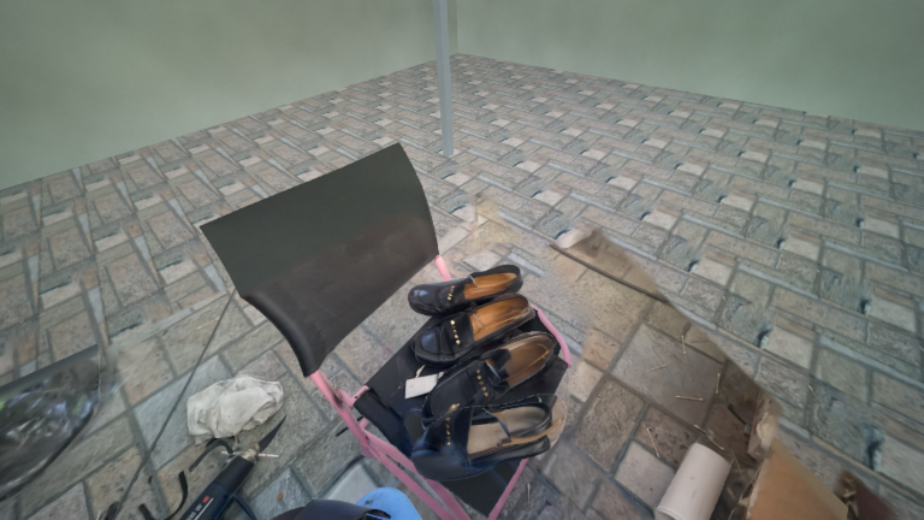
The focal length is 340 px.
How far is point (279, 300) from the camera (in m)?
0.579
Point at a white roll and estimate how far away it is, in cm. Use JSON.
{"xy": [708, 470], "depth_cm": 81.2}
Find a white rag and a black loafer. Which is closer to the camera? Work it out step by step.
White rag: pixel (247, 396), depth ≈ 99.5 cm
Black loafer: pixel (474, 285), depth ≈ 85.1 cm
Depths: 85.1 < 99.5
Answer: black loafer
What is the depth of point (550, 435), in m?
0.563
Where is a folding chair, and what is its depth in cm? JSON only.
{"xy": [331, 247], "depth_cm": 64.3}
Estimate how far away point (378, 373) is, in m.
0.742
